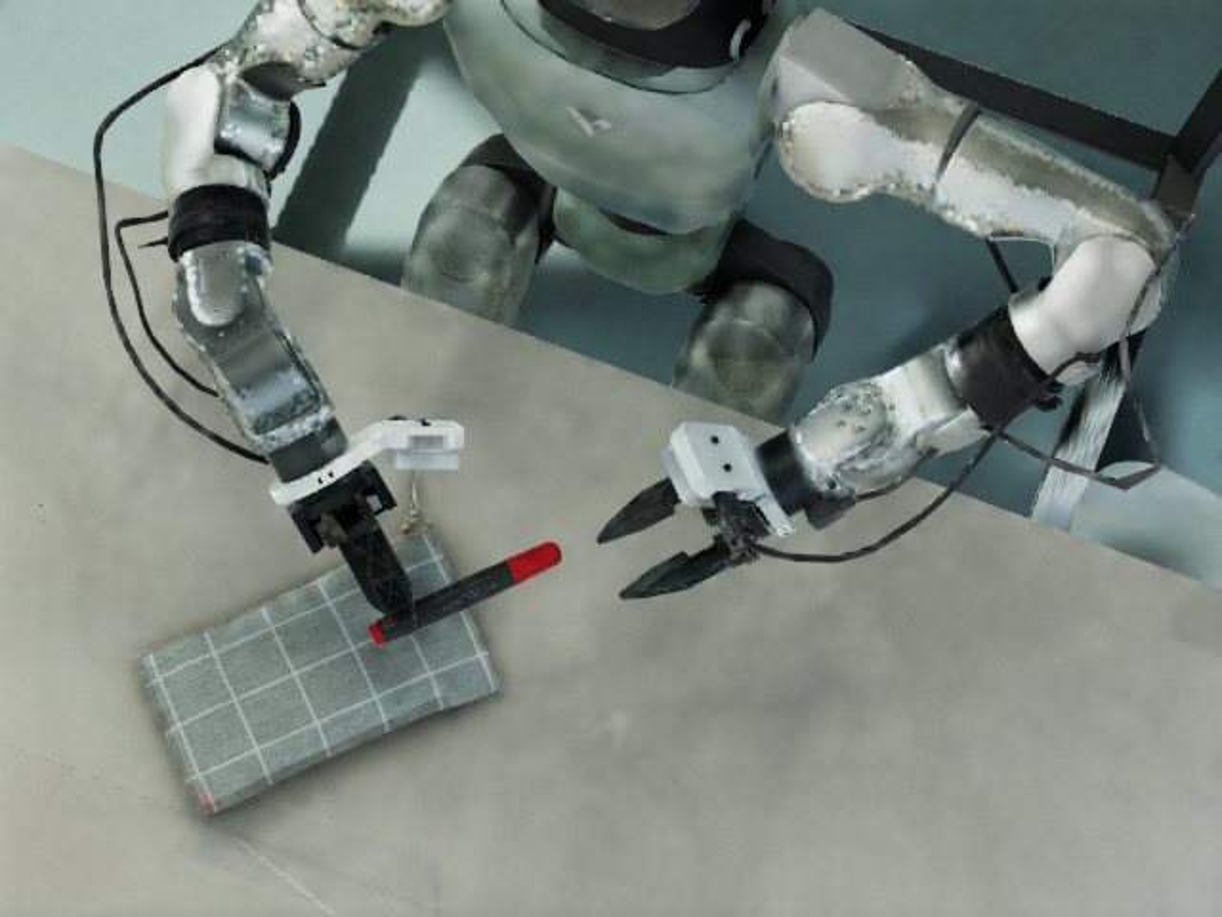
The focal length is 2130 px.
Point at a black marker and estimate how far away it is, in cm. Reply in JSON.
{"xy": [436, 604], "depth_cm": 134.1}
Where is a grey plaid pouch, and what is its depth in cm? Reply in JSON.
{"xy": [266, 698], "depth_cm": 137.6}
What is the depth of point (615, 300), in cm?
235.2
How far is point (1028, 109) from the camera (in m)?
2.323
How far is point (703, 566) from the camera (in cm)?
131.8
